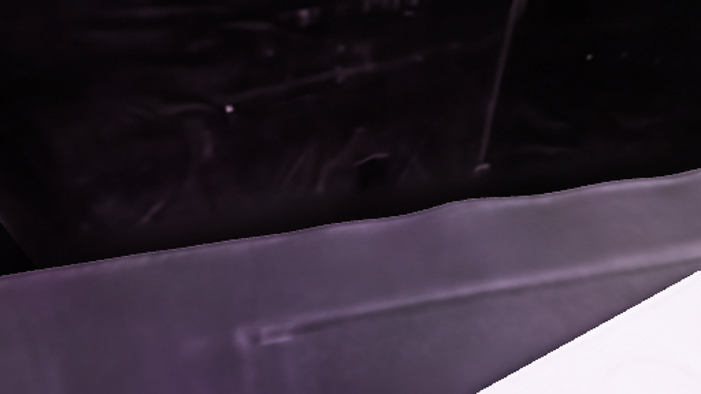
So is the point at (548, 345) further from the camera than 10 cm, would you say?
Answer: Yes.
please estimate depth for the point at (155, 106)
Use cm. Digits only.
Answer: 65.5
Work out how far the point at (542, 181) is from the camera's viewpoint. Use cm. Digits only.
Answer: 105.7
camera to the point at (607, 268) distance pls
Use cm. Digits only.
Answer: 28.5
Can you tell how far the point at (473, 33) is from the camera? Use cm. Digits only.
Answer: 78.2
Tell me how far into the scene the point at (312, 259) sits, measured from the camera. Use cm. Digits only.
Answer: 28.6
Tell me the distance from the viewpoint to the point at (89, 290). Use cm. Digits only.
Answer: 27.2
